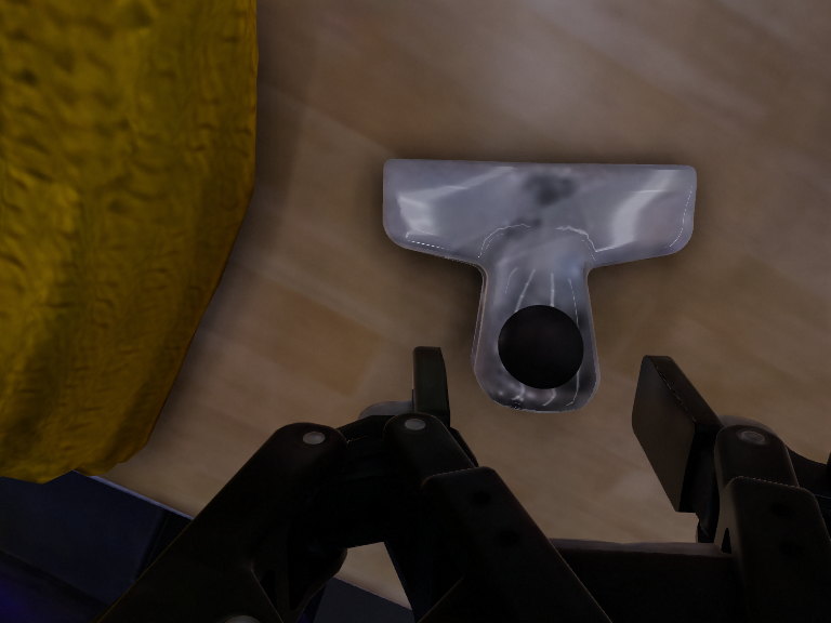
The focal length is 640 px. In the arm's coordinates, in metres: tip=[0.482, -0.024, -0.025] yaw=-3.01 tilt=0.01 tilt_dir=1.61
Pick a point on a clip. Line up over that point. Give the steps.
Clip: at (529, 206)
Going straight down, the gripper lands at: (518, 331)
Offset right in the image ≈ -0.002 m
Offset up in the image ≈ 0.042 m
Image right, in the arm's axes = (cos(yaw), sin(yaw)) = (cos(-3.01), sin(-3.01)) = (-0.991, -0.131)
Image up, in the arm's axes = (-sin(yaw), cos(yaw)) = (0.131, -0.991)
Move = offset right * image right + offset up * image up = -0.002 * (-0.991, -0.131) + 0.042 * (0.131, -0.991) = (0.007, -0.041) m
Goal = tip + move = (0.482, -0.024) + (0.007, -0.041) = (0.489, -0.065) m
Distance to move = sqrt(0.007^2 + (-0.041)^2) = 0.042 m
Lined up before the move (within 0.02 m)? 0.042 >= 0.02, so no
